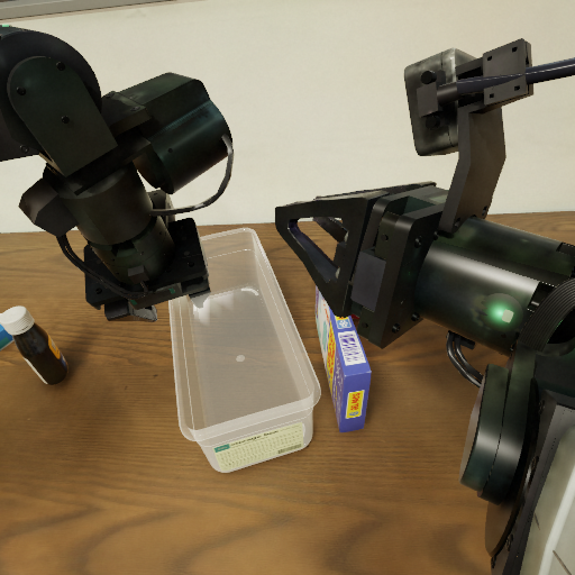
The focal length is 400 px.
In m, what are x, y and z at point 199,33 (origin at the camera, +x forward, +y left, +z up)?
(0.585, 0.130, 0.375)

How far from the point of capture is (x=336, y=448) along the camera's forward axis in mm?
425

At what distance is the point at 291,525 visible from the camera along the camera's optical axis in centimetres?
37.3

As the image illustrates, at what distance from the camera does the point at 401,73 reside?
601 mm

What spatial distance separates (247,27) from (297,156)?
0.205m

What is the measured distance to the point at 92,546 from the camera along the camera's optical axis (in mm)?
374

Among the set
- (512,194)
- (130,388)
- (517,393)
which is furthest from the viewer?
(512,194)

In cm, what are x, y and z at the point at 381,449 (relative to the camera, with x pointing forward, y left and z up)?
(42.0, -9.9, -17.2)

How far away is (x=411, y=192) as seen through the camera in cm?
20.3

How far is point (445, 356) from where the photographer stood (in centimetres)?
50.5

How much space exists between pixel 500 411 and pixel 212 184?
0.692 meters

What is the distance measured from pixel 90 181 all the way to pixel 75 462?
0.341m

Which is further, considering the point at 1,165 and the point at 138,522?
the point at 1,165

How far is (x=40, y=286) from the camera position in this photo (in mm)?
692

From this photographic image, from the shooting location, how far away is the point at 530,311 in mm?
160

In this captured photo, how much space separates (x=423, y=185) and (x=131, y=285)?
243 mm

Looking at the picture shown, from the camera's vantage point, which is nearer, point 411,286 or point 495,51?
point 495,51
